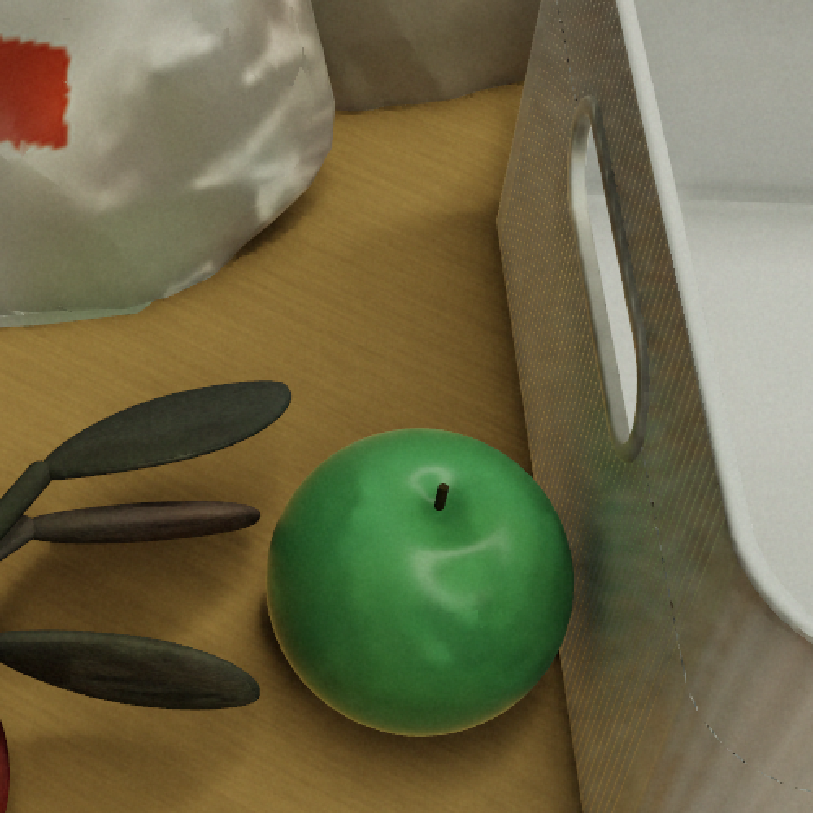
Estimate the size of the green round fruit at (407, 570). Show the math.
Actual span ≈ 7.6 cm
Edge pixels: (310, 473), (528, 691)
Span in the image = √((528 - 310)² + (691 - 473)²) = 308 px
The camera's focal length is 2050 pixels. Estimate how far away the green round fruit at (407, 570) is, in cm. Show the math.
Depth = focal length × actual span / span in the image = 2050 × 7.6 / 308 = 50.6 cm
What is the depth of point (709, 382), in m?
0.41
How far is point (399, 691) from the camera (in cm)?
49.5
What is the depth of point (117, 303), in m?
0.63
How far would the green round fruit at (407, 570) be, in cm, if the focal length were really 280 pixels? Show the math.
Depth = focal length × actual span / span in the image = 280 × 7.6 / 308 = 6.9 cm
